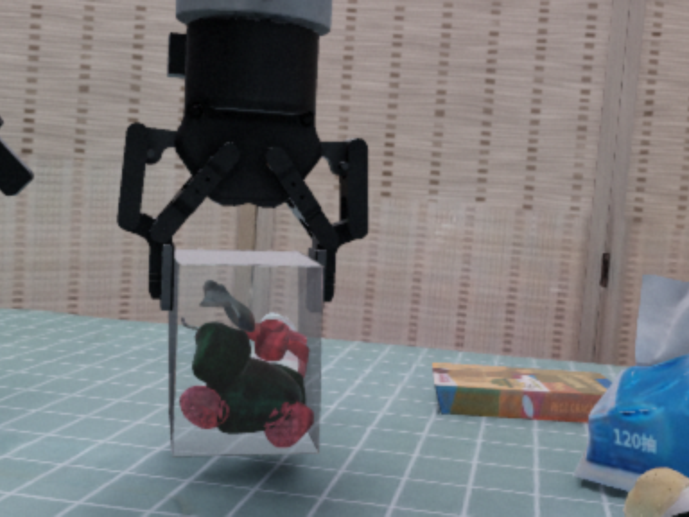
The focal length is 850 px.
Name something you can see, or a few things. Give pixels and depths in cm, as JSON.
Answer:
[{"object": "tissue", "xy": [664, 311], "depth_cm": 51.8}, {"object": "clear plastic box", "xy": [244, 383], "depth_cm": 47.4}]

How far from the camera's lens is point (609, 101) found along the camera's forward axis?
118.9 centimetres

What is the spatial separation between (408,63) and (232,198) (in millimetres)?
775

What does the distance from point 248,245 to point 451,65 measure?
387 mm

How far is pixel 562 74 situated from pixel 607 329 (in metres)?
0.37

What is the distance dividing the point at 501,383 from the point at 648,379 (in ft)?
0.58

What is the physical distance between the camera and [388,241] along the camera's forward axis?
121.9cm

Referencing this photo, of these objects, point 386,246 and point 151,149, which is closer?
point 151,149

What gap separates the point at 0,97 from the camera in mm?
1174

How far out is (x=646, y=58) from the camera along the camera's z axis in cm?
119.3

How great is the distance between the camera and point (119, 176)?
120.0cm

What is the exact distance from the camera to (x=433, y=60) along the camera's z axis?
47.39 inches

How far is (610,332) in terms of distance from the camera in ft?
3.96

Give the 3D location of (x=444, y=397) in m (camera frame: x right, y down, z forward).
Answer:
(0.076, 0.106, 0.645)

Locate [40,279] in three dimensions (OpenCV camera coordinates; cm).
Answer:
(-42.0, 2.9, 119.5)

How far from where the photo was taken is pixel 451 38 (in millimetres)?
1201

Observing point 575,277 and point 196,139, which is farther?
point 575,277

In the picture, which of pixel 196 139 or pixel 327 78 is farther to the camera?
pixel 327 78
